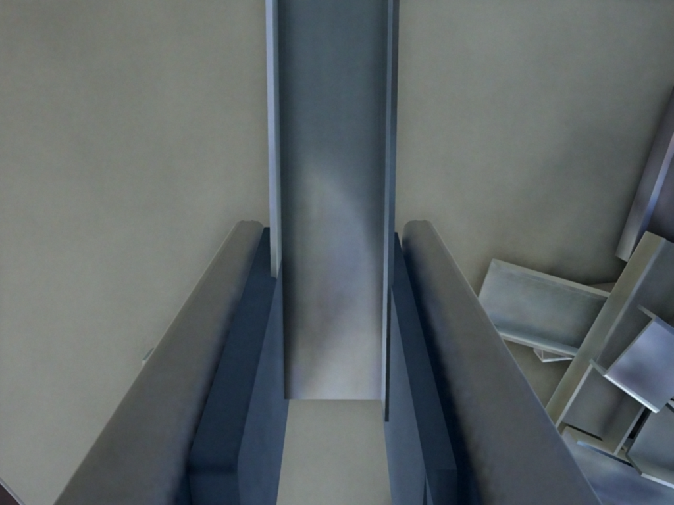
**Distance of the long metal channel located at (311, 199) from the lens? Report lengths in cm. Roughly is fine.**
Seen from the camera, the long metal channel located at (311, 199) lies at a depth of 7cm.

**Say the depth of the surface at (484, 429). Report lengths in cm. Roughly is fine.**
The estimated depth of the surface at (484, 429) from the camera is 4cm.

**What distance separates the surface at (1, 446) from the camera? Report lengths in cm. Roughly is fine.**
The depth of the surface at (1, 446) is 13cm.

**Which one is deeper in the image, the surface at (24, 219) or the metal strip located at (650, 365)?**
Of the metal strip located at (650, 365) and the surface at (24, 219), the one with the larger depth is the surface at (24, 219).

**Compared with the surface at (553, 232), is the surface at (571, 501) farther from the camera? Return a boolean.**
False

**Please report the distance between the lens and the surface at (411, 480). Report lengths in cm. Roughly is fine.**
The camera sees the surface at (411, 480) at a depth of 5cm.

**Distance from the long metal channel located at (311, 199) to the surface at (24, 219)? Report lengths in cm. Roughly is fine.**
The 3D distance between the surface at (24, 219) and the long metal channel located at (311, 199) comes to 8cm.

